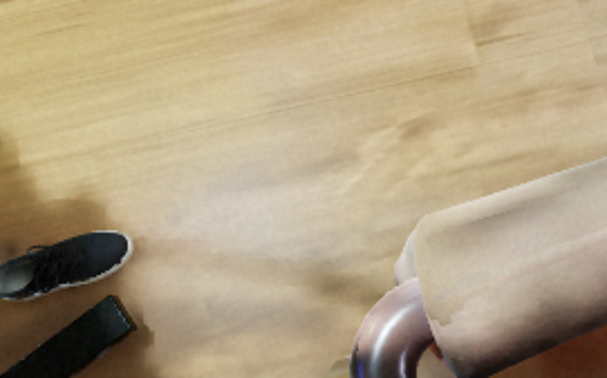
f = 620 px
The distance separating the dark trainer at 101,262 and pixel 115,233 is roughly fifty-three millimetres.
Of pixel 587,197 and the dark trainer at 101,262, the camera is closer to pixel 587,197.
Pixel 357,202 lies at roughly one thousand sixty millimetres from the camera.
